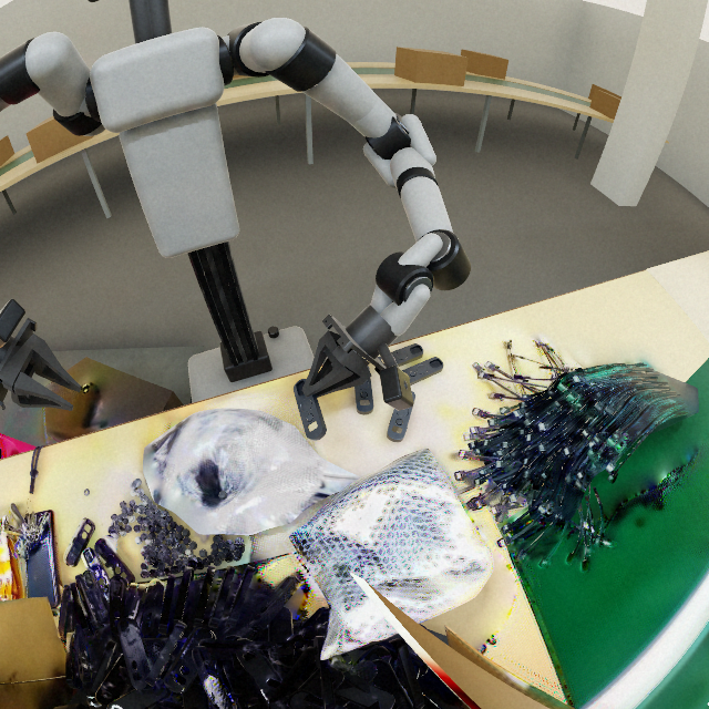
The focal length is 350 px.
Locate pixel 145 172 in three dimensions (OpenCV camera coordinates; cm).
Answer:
(-34.5, -30.1, 45.5)

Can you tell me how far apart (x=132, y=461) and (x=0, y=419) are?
5.642 feet

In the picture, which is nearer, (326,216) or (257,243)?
(257,243)

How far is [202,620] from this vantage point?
299 mm

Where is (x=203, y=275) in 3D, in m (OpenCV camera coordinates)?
(-0.372, -0.195, 0.795)

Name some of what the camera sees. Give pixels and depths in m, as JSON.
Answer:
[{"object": "brown cardboard", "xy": [483, 692], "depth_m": 0.071}, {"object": "grey housing", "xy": [320, 431], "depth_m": 0.435}, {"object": "bubble wrap bag", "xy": [417, 546], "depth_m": 0.361}]

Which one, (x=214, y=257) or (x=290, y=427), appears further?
(x=214, y=257)

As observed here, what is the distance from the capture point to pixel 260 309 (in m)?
1.65

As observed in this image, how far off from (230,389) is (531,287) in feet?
5.48

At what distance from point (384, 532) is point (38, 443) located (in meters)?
1.73

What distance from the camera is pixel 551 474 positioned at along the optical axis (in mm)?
421

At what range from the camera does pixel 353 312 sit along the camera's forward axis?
1652mm

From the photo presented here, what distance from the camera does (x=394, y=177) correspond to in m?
0.51

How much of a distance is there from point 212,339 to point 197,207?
1.07 metres

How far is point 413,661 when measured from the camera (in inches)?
10.57

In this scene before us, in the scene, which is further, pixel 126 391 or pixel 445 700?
pixel 126 391

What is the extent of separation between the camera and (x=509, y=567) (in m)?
0.39

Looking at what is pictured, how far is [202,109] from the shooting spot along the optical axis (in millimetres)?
419
